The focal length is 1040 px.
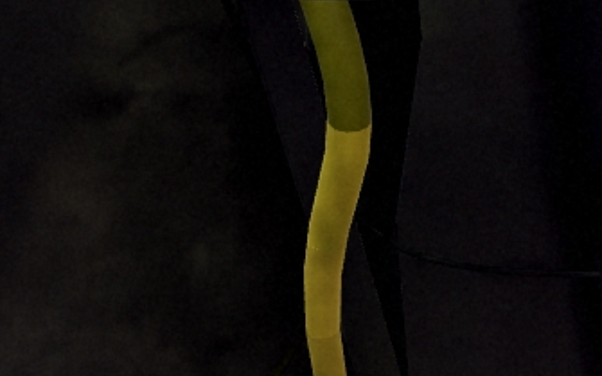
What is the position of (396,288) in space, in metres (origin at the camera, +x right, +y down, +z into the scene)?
(0.087, 0.092, 0.966)

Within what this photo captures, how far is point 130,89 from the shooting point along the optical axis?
113.2 cm

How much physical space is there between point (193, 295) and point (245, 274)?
5.5 cm

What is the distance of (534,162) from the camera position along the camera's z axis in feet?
3.562

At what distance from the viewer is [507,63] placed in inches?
45.16

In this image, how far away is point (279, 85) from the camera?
9.85 inches

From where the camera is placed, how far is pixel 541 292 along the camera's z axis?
1016mm

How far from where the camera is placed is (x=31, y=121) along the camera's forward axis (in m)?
1.111

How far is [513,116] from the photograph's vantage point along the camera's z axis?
1.114m

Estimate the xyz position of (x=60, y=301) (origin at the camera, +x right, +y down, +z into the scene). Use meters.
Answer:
(-0.236, 0.111, 1.010)

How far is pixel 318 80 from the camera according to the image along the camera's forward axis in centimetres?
113.7

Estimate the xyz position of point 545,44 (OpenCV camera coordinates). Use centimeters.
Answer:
(26.4, -15.6, 113.4)

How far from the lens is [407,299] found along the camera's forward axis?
101.2 cm
